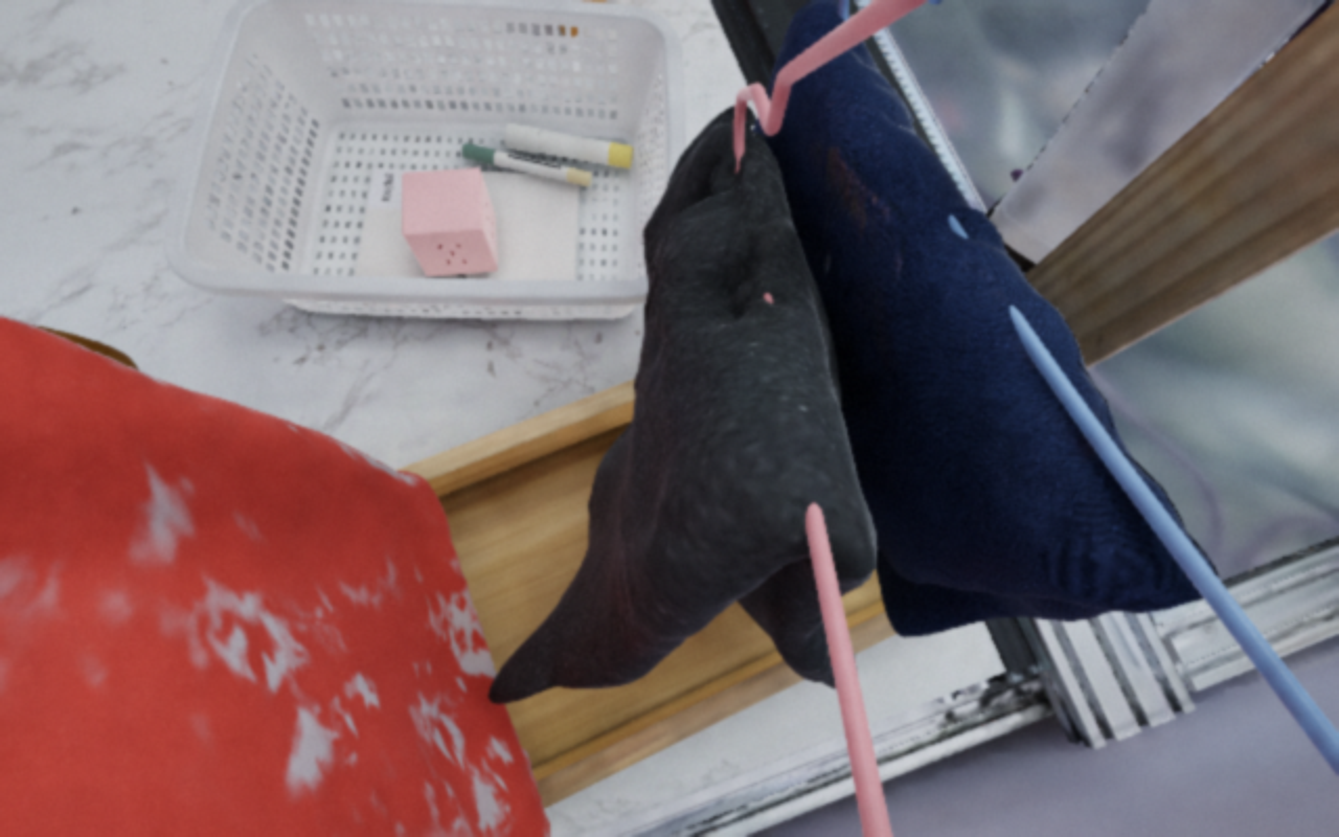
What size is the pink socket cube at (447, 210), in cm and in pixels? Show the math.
Actual size ≈ 8.1 cm
Edge pixels: (445, 169), (452, 273)
Size in pixels = √((452 − 445)² + (273 − 169)²) = 104 px
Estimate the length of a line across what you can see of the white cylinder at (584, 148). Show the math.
Actual size ≈ 8.7 cm
Edge pixels: (538, 140), (633, 157)
Size in pixels = √((633 − 538)² + (157 − 140)²) = 97 px
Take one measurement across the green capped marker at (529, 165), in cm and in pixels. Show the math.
Actual size ≈ 9.1 cm
Edge pixels: (494, 157), (591, 179)
Size in pixels = √((591 − 494)² + (179 − 157)²) = 99 px
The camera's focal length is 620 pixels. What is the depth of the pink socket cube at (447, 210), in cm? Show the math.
Depth = focal length × actual size / size in pixels = 620 × 8.1 / 104 = 48.3 cm
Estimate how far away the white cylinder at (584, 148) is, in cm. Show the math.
Depth = focal length × actual size / size in pixels = 620 × 8.7 / 97 = 55.6 cm
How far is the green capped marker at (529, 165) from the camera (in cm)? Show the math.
Depth = focal length × actual size / size in pixels = 620 × 9.1 / 99 = 57.0 cm
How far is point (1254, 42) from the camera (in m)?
0.256
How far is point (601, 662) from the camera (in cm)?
23.9
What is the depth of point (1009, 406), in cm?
15.3
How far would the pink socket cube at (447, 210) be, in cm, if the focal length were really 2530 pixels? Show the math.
Depth = focal length × actual size / size in pixels = 2530 × 8.1 / 104 = 197.0 cm
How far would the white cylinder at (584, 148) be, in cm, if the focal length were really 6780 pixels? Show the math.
Depth = focal length × actual size / size in pixels = 6780 × 8.7 / 97 = 608.1 cm
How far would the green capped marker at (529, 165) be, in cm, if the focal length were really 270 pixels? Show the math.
Depth = focal length × actual size / size in pixels = 270 × 9.1 / 99 = 24.8 cm
